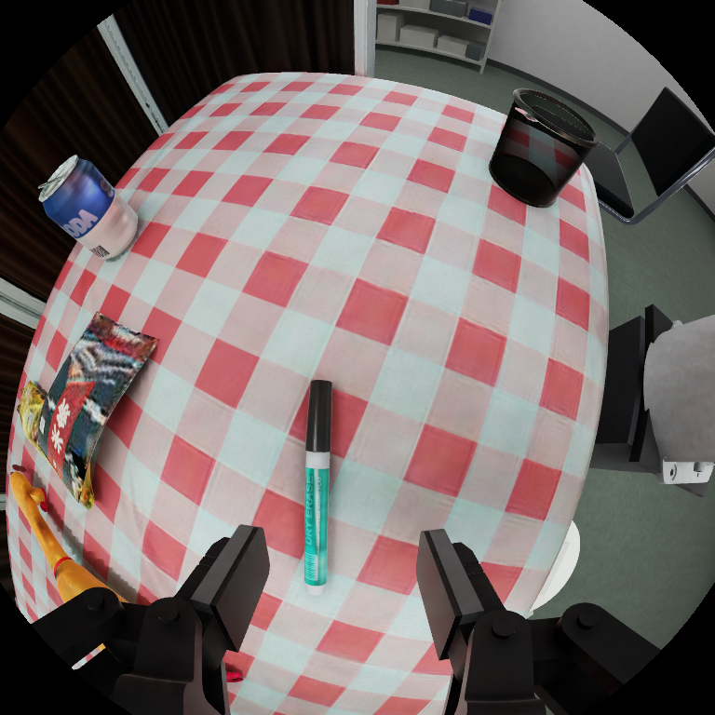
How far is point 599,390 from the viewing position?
0.19 metres

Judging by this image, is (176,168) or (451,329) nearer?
(451,329)

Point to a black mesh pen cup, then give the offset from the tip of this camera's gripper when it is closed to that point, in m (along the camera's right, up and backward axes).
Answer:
[541,135], offset (0.157, 0.246, -0.082)

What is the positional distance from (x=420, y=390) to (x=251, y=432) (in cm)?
11.8

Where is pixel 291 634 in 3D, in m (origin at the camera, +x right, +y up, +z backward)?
(-0.050, -0.211, -0.146)

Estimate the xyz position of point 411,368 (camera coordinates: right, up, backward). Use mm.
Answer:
(37, -7, -194)

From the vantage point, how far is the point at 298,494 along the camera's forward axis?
17.5cm

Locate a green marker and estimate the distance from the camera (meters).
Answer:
[319, 508], 0.159 meters

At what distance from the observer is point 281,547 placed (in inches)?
6.52

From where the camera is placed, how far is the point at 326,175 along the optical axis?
240 mm

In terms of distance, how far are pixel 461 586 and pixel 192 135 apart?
1.635 ft

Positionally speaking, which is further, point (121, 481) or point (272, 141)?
point (272, 141)

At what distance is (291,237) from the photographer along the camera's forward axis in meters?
0.22

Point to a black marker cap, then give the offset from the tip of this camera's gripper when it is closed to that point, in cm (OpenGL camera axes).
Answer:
[316, 401], offset (-2.0, 3.6, -10.0)

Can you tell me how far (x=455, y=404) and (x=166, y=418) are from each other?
0.704 feet

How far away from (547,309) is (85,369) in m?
0.40

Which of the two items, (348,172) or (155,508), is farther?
(348,172)

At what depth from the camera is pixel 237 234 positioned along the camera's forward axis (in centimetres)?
22.5

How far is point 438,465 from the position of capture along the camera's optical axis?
0.18 metres

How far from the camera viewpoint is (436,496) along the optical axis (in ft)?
0.57
